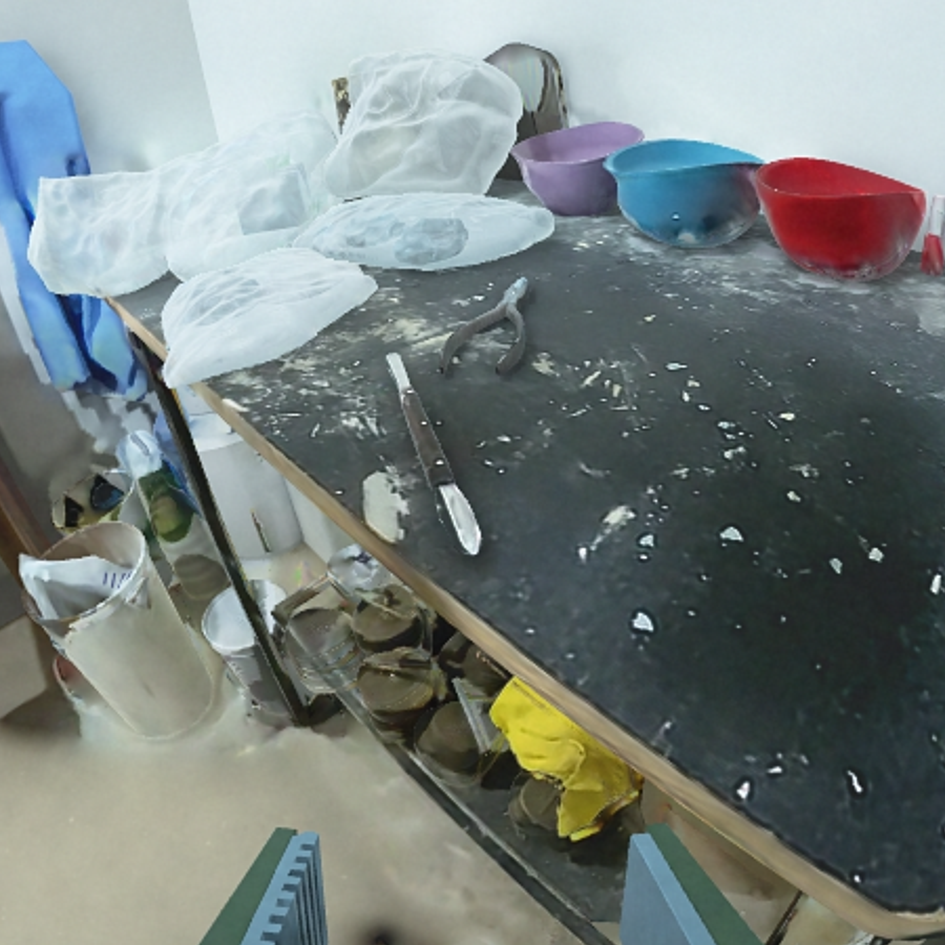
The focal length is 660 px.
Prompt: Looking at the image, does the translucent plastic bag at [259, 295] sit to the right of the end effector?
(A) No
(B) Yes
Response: (A)

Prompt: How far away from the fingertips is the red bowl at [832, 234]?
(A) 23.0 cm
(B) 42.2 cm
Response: (B)

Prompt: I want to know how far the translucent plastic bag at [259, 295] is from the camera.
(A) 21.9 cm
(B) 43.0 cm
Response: (B)

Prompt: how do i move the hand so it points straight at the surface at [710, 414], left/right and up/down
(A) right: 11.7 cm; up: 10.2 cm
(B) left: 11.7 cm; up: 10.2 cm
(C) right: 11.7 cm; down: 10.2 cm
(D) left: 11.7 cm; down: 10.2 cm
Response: (A)

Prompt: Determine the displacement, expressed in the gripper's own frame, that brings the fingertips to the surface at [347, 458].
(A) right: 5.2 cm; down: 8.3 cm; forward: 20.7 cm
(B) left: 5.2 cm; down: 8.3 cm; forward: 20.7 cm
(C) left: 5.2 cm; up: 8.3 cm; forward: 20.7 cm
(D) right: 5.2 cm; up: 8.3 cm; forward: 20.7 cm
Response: (C)

